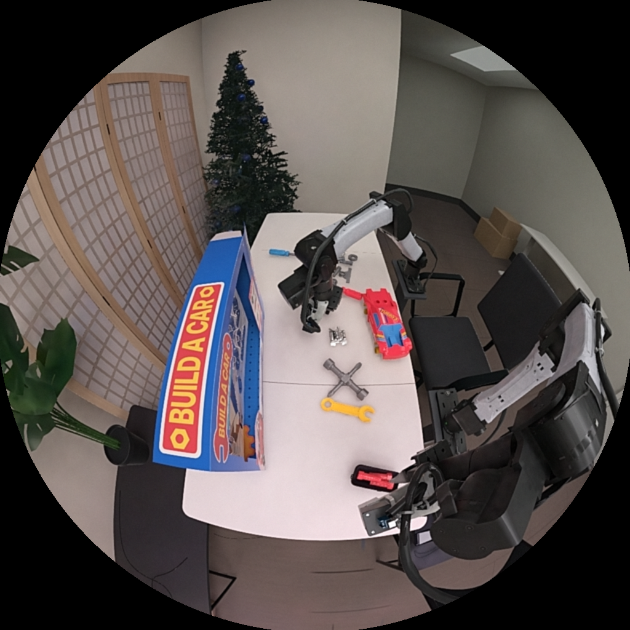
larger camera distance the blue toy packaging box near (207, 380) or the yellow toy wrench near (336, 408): The yellow toy wrench
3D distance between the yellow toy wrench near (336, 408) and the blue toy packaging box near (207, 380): 0.359m
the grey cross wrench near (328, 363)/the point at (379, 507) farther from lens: The grey cross wrench near (328, 363)
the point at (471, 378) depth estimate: 0.590m
